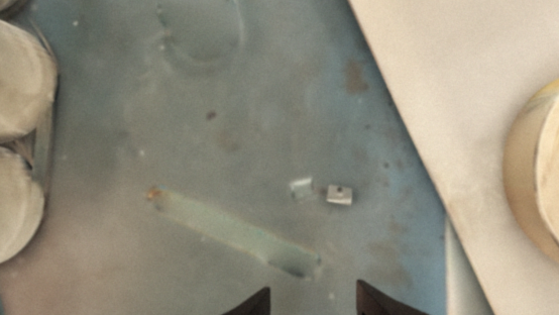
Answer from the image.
Horizontal and vertical move so the jaws point at point x=296, y=95? I need it in m. Roughly is fine.
0.01m left, 0.10m up
In which direction and by how much should the end effector translate sideways to align with point x=144, y=270? I need it in m. Roughly is fine.
0.12m left
Looking down the gripper's axis, how far ahead of the tips is point x=144, y=270? I need it in m. Roughly is fine.
0.06m
Give the along-axis distance from the fingertip plane to point x=296, y=95. I need it in m. Roughly is fine.
0.08m
